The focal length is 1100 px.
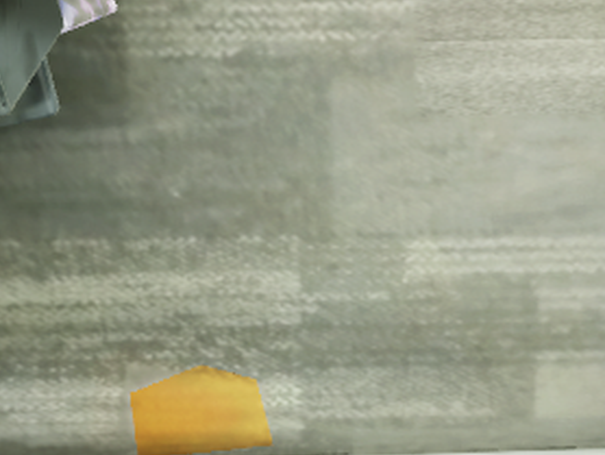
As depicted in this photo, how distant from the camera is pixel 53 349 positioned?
104.5 cm

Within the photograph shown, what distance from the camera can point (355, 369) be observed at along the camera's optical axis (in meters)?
1.043

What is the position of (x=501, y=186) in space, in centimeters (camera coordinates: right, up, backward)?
(18.2, 3.8, -99.0)

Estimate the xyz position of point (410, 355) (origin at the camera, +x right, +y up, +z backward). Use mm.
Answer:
(103, -122, -1037)

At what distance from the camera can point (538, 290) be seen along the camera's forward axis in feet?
3.335

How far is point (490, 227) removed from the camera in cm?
100.1

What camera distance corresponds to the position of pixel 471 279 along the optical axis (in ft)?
3.331

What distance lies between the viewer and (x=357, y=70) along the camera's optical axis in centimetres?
96.6

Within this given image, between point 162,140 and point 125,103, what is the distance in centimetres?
4.6

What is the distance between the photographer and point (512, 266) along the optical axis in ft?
3.316

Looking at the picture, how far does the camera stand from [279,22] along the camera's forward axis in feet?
3.137

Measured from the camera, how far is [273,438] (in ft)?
3.492

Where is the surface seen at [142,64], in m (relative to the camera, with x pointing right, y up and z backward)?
(-0.140, 0.144, -0.970)
